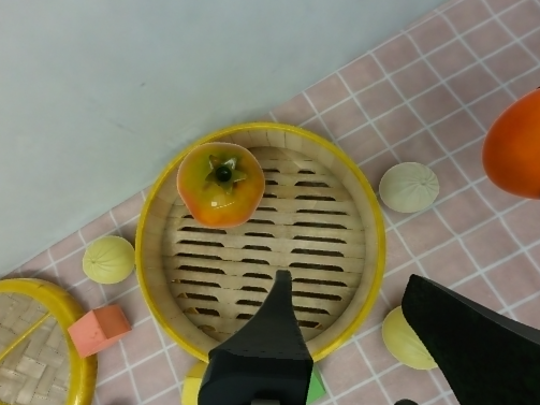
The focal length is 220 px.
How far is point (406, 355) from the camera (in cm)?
19.1
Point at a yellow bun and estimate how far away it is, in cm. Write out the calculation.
Location: (110, 264)
Edge pixels: (108, 236), (108, 283)
Size in the image = 283 - 236 = 47 px
Real size ≈ 5.2 cm
Distance from the camera = focal length × real size / size in the image = 220 × 5.2 / 47 = 24.3 cm
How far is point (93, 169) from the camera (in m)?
0.22
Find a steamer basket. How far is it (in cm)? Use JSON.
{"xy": [155, 216], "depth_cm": 22.7}
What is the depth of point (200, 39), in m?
0.17
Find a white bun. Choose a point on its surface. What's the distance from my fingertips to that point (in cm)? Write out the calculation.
Where the fingertips would meet: at (347, 286), depth ≈ 11.9 cm
White bun: at (405, 197), depth ≈ 21.3 cm
Forward = object depth - fingertip depth = 21.3 - 11.9 = 9.4 cm
Right of the fingertips ≈ 9.2 cm
Down from the fingertips ≈ -6.0 cm
Straight-line distance = √(forward² + right² + down²) = √(9.4² + 9.2² + (-6.0)²) = 14.5 cm
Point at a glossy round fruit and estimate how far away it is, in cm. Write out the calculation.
Location: (213, 201)
Edge pixels: (177, 185), (265, 185)
Size in the image = 265 - 177 = 88 px
Real size ≈ 7.1 cm
Distance from the camera = focal length × real size / size in the image = 220 × 7.1 / 88 = 17.8 cm
